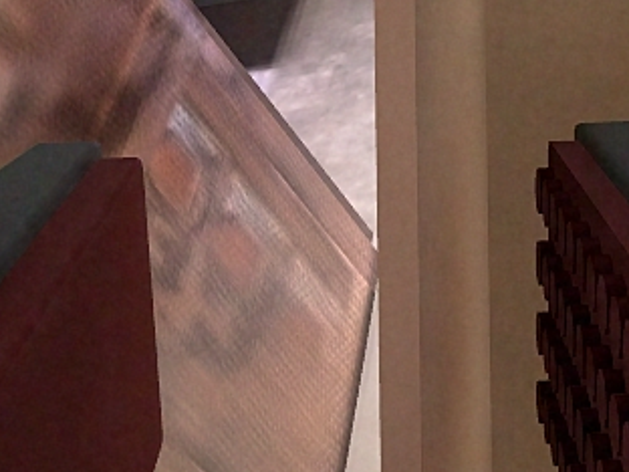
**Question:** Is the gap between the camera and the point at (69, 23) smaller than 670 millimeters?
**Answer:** yes

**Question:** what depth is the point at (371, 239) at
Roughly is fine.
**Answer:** I'd say 36 centimeters.

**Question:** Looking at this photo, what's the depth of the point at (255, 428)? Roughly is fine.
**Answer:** The depth is 29 centimeters.

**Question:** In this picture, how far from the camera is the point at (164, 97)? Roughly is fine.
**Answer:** 30 centimeters from the camera.

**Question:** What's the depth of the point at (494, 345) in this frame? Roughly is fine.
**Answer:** 15 centimeters.

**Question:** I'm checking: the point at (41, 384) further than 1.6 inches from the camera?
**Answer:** yes

